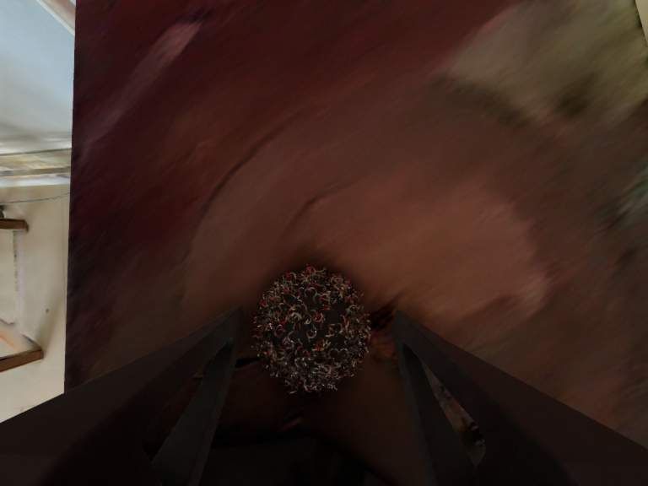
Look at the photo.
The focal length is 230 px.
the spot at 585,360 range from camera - 12.8 cm.
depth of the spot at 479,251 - 13.2 cm.
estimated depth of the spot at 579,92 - 14.5 cm.
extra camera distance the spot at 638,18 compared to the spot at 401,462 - 2.8 cm.
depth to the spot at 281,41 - 14.5 cm.
